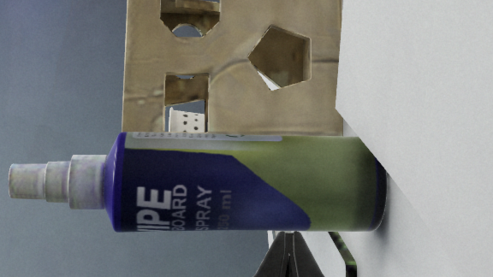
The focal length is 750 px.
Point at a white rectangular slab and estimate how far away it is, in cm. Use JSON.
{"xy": [430, 86], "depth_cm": 29.0}
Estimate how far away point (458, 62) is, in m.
0.261
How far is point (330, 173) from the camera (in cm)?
37.4
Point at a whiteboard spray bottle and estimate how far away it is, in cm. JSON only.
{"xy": [343, 168], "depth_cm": 37.6}
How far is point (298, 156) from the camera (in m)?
0.376
